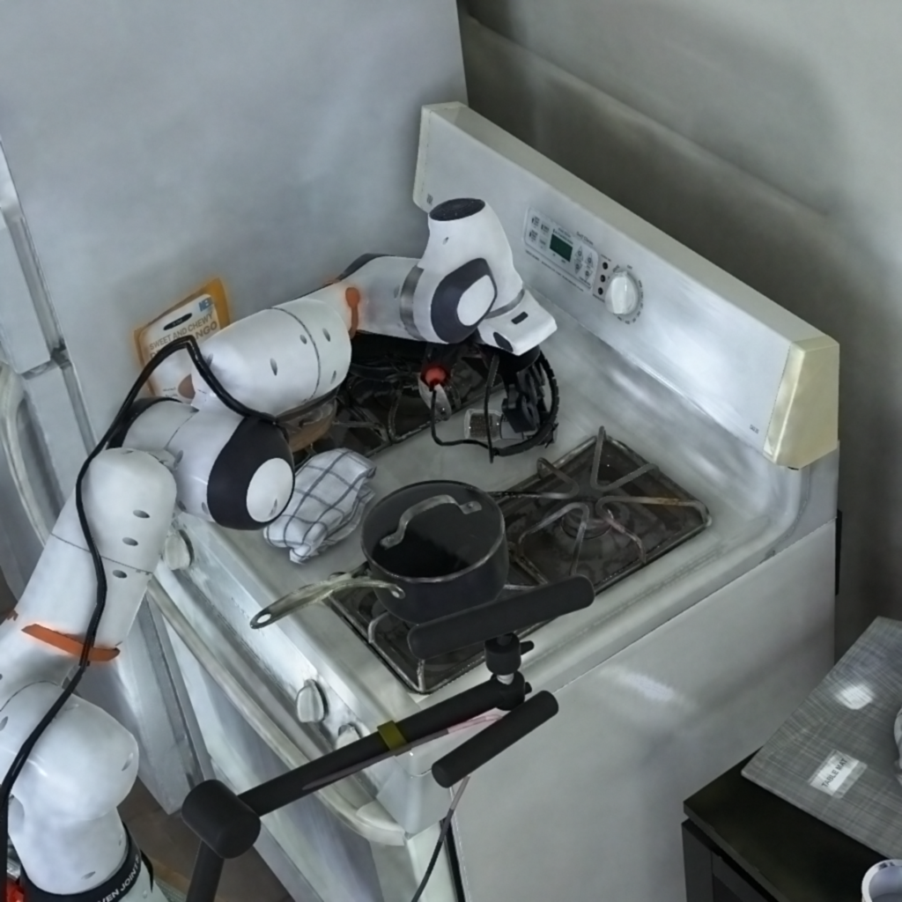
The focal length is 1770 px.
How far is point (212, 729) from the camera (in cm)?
275.3
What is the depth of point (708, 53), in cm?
223.1
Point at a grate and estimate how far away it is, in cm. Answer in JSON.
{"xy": [613, 581], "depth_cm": 211.5}
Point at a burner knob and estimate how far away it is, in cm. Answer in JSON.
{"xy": [180, 555], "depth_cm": 233.5}
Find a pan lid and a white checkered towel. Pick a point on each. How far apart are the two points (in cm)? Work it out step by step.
Pan lid: pixel (454, 546), depth ≈ 200.9 cm
White checkered towel: pixel (327, 480), depth ≈ 223.0 cm
Gap across the image ≈ 17.5 cm
Depth gap = 223.0 - 200.9 = 22.1 cm
Straight-line distance = √(gap across the image² + depth gap²) = √(17.5² + 22.1²) = 28.2 cm
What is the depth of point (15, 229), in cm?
223.9
